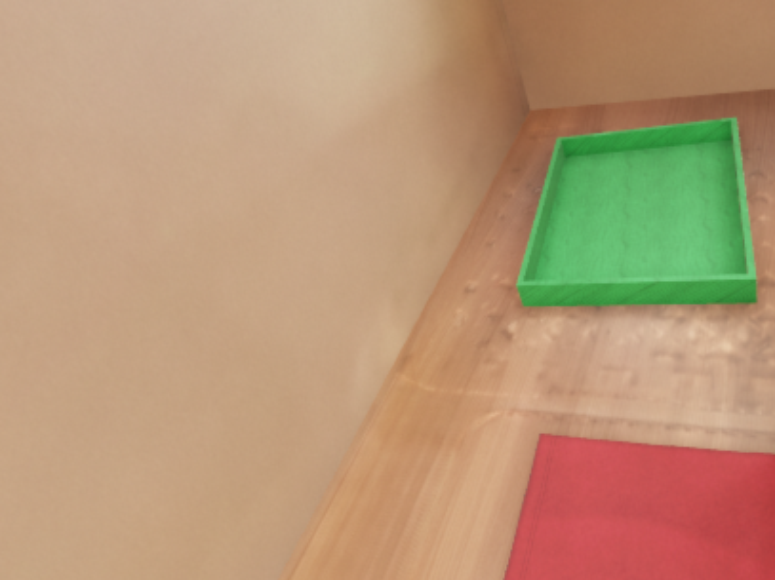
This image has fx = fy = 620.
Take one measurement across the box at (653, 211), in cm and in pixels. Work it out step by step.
True size ≈ 27.9 cm
Edge pixels: (535, 214), (748, 210)
Apparent size = √((748 − 535)² + (214 − 210)²) = 213 px
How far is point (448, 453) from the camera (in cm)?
66.5
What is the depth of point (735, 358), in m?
0.66
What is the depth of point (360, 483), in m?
0.67
